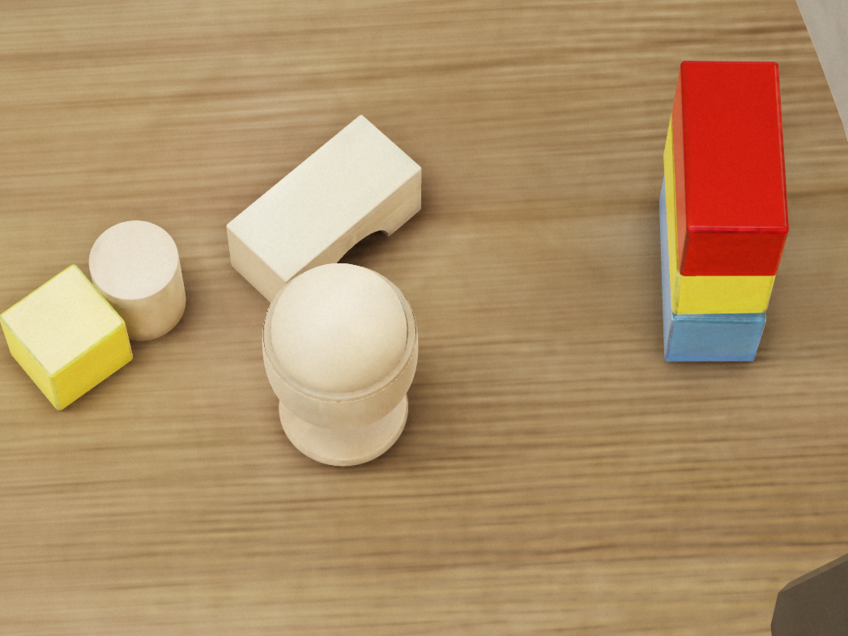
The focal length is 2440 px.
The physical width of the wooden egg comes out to 4.1 cm.
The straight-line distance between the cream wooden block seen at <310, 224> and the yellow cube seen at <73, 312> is 8.2 cm.
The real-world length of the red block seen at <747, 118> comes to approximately 6.6 cm.
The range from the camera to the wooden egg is 72.8 cm.
